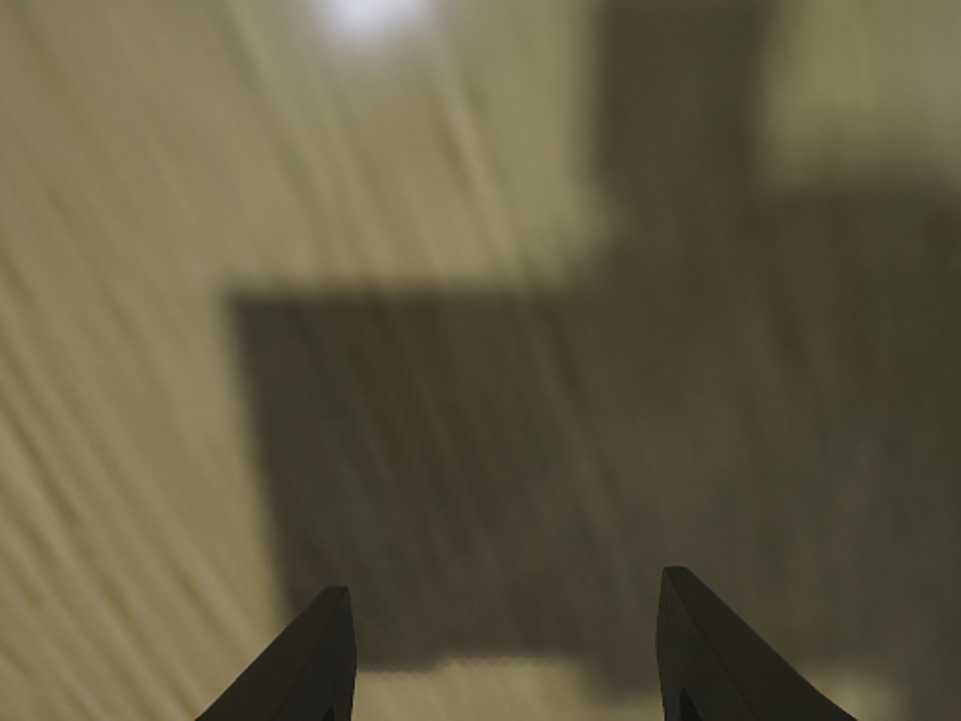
The gripper is lined up with pixel (380,107) once it moves 1.6 cm to the left and 6.1 cm up.
The gripper is lined up with pixel (391,451) once it moves 1.7 cm to the left and 1.1 cm up.
The gripper is lined up with pixel (72,89) once it moves 5.3 cm to the left and 6.4 cm up.
Pixel (72,89) is at a depth of 10.3 cm.
